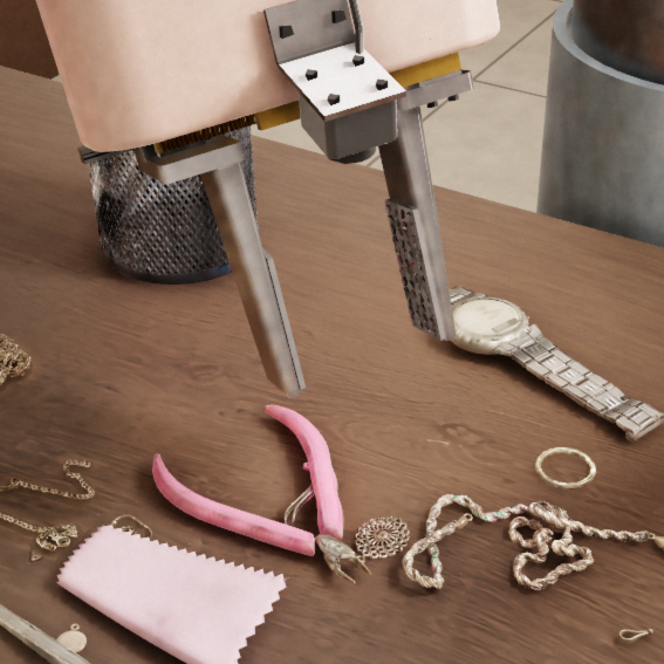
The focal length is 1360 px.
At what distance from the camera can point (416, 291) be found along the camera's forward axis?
1.614ft

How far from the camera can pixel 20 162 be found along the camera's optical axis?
76.5 cm

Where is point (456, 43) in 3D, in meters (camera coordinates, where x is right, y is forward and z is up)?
(0.041, 0.447, 0.095)

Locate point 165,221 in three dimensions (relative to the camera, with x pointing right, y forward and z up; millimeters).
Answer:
(-78, 636, 52)

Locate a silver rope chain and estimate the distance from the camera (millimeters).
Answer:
[540,583], 490 millimeters

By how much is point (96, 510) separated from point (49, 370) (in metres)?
0.10

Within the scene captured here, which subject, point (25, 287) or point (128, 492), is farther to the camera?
point (25, 287)

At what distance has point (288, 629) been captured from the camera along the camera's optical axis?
0.48m

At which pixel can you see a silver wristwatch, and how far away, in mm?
(472,316), 613 mm

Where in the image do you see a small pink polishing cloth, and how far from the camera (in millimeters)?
(235, 600), 484 millimeters

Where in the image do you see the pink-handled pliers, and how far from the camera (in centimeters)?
(231, 521), 51.3 centimeters

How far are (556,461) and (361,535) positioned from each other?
91 mm

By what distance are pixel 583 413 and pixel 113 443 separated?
0.648 feet

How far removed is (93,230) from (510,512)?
291mm

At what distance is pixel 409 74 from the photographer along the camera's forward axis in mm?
451

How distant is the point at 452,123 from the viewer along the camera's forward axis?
2440mm

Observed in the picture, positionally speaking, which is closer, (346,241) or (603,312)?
(603,312)

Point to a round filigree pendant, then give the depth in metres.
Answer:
(378, 533), 0.512 metres

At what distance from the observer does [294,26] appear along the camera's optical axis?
422 mm

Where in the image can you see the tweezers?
(6,620)

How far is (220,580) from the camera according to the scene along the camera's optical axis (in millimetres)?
493

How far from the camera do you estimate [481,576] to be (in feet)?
1.63
